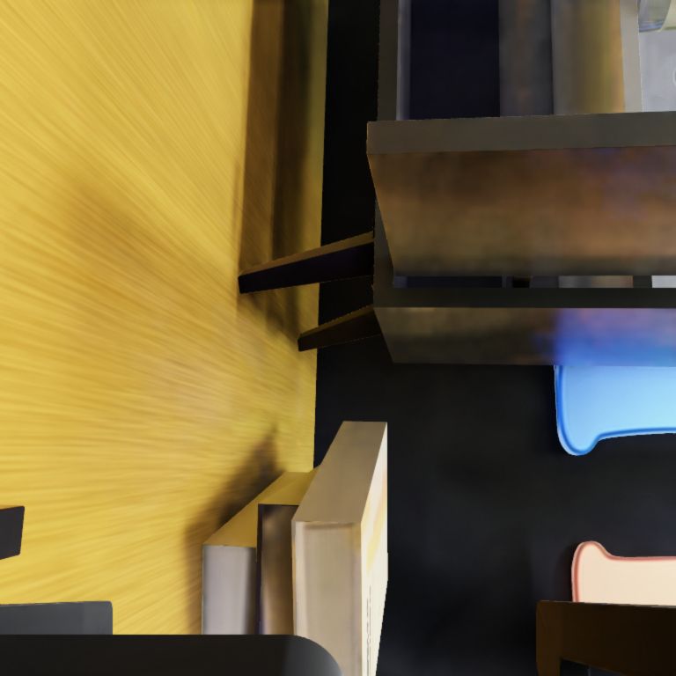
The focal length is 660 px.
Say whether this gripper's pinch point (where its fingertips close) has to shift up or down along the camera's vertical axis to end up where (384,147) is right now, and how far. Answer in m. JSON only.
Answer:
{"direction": "up", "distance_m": 0.146}

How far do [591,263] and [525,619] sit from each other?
721 mm

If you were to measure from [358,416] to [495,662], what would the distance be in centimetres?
46.0

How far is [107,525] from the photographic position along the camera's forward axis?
33.6 cm

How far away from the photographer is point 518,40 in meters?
0.88

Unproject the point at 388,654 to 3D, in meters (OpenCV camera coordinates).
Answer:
(0.081, 0.505, 1.055)

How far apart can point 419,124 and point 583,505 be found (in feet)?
2.83

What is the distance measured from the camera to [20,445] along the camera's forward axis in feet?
0.87

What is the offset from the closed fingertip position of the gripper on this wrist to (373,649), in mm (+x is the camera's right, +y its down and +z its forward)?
(31, 183, 382)

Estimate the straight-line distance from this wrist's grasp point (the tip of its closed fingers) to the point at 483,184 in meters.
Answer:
0.24

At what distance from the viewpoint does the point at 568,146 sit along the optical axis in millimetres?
278

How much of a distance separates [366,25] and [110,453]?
37.74 inches

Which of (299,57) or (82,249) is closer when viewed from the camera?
(82,249)

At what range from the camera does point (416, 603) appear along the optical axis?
1039 mm

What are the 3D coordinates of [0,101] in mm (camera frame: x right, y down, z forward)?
(-128, -89, 251)

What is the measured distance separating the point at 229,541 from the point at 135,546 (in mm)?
124

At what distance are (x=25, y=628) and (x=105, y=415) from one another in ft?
0.79

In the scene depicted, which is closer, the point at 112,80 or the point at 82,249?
the point at 82,249

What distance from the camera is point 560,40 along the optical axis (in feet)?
2.67

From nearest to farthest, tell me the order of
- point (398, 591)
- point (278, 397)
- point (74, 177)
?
point (74, 177), point (278, 397), point (398, 591)

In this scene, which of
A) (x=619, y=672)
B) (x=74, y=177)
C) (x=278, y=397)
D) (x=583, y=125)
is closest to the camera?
(x=619, y=672)

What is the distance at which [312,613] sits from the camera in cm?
43.4

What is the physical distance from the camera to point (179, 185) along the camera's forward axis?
16.94 inches

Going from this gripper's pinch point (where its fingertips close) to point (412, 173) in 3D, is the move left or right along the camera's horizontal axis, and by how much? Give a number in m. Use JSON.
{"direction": "right", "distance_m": 0.038}

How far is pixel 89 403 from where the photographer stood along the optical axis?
0.32 meters

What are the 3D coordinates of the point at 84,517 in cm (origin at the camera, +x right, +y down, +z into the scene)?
(-12.0, 8.5, 31.3)
